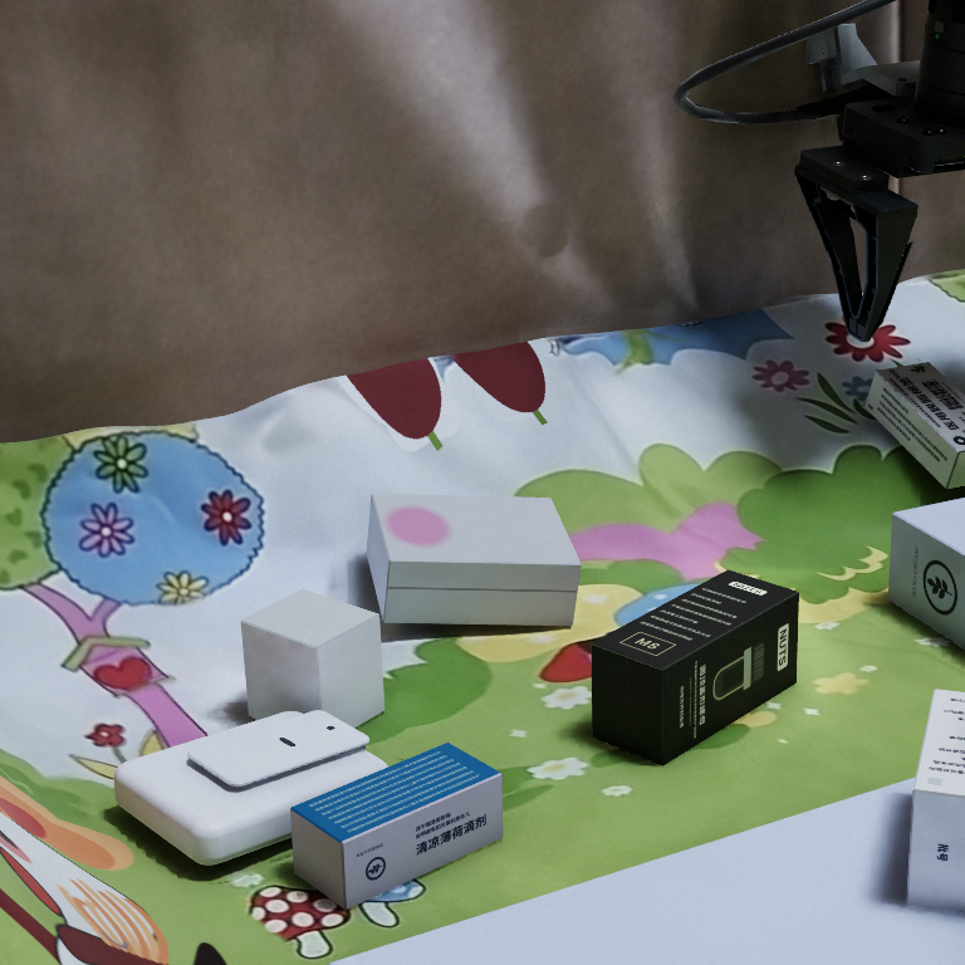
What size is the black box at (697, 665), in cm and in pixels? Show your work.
Physical size ~ 9.3 cm
Opposite edges: (591, 723), (799, 611)
Size in the image = sqrt((799 - 591)**2 + (723 - 611)**2) = 236 px
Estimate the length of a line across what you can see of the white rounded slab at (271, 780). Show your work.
Physical size ~ 8.4 cm
Opposite edges: (142, 821), (366, 751)
Size in the image = sqrt((366 - 142)**2 + (821 - 751)**2) = 235 px
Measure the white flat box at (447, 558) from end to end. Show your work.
Physical size ~ 9.4 cm
Opposite edges: (367, 557), (580, 562)
Size in the image = sqrt((580 - 367)**2 + (562 - 557)**2) = 213 px
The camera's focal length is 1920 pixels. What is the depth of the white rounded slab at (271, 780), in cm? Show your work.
Depth = focal length * physical size / size in the image = 1920 * 8.4 / 235 = 68.6 cm
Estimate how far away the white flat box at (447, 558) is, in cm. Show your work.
Depth = focal length * physical size / size in the image = 1920 * 9.4 / 213 = 84.7 cm
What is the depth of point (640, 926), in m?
0.581
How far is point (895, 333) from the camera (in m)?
1.007
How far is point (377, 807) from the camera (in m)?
0.627
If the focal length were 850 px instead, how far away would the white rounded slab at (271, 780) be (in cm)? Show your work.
Depth = focal length * physical size / size in the image = 850 * 8.4 / 235 = 30.4 cm
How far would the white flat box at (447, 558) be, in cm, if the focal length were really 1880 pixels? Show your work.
Depth = focal length * physical size / size in the image = 1880 * 9.4 / 213 = 83.0 cm
